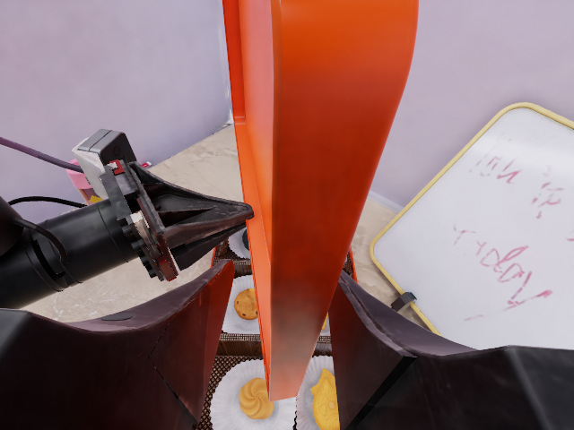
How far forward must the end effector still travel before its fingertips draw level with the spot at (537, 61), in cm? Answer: 30.2 cm.
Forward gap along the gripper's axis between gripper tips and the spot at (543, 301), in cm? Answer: 7.9 cm.
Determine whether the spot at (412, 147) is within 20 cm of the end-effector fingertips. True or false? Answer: False.
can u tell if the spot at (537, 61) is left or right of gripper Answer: Right.
